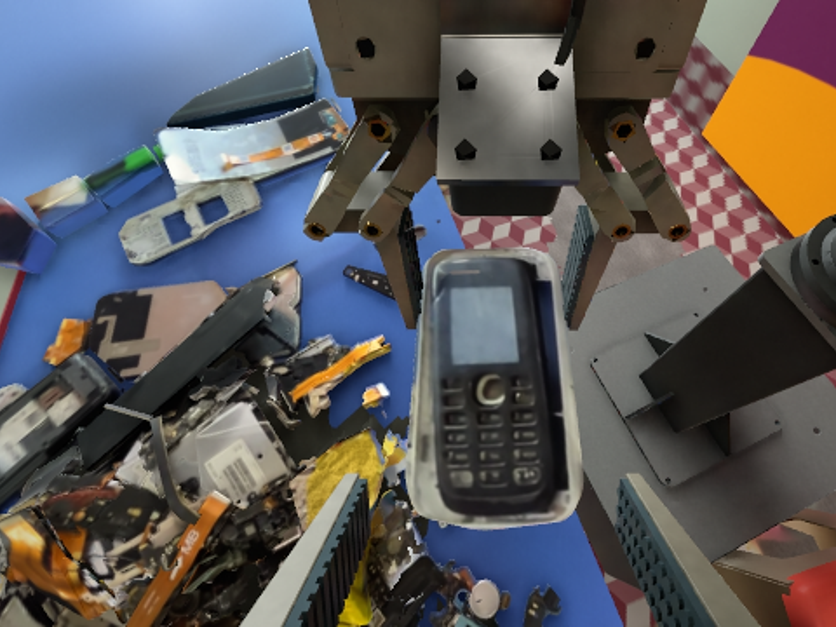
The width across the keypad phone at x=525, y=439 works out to 6.6 cm.
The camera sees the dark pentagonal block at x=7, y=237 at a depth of 32.0 cm.
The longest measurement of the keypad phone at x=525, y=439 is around 12.0 cm.
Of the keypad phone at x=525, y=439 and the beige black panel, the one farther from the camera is the beige black panel.
